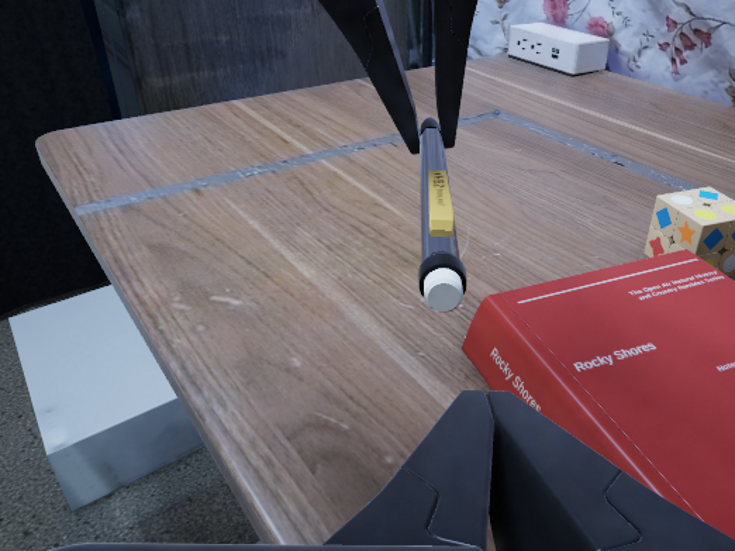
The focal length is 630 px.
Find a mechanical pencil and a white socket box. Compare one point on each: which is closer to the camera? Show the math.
Mechanical pencil: at (449, 275), depth ≈ 12.5 cm
White socket box: at (580, 58), depth ≈ 89.4 cm
Comparison: 12.5 < 89.4
Closer: mechanical pencil
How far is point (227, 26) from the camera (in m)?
1.844
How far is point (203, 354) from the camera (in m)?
0.371
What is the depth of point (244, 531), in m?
1.232
